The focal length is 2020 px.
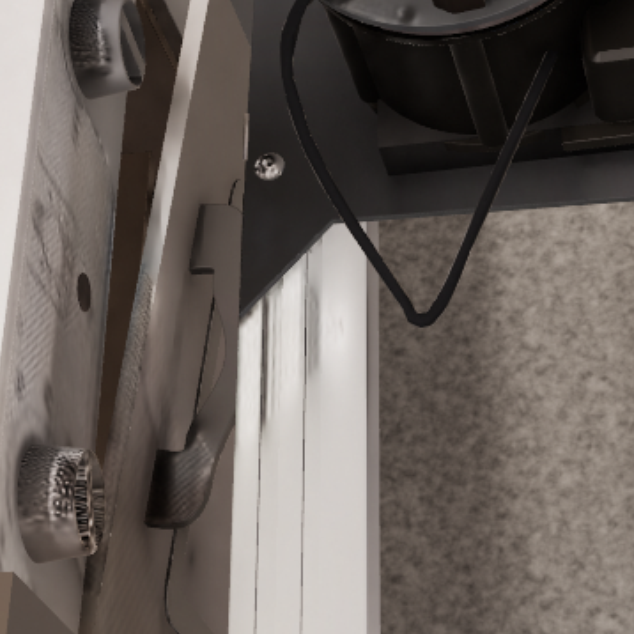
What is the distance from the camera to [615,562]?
1.276 m

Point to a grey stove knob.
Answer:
(45, 519)

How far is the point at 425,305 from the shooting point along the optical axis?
138.5cm

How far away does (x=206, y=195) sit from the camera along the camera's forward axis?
83.4 centimetres

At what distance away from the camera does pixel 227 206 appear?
0.822 m

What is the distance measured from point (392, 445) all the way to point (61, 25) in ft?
2.146

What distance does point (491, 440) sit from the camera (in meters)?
1.331

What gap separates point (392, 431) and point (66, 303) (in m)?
0.647

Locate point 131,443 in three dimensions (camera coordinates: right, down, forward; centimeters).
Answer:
(-6.9, 4.7, 75.1)

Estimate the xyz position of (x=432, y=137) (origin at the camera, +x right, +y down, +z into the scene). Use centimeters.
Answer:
(3.5, -5.4, 60.8)

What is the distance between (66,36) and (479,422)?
0.653 m

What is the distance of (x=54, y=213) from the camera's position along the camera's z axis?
71.4cm

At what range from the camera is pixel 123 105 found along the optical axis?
80.5 centimetres

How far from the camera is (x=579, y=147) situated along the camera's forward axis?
0.600m

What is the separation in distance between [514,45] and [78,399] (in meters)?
0.240
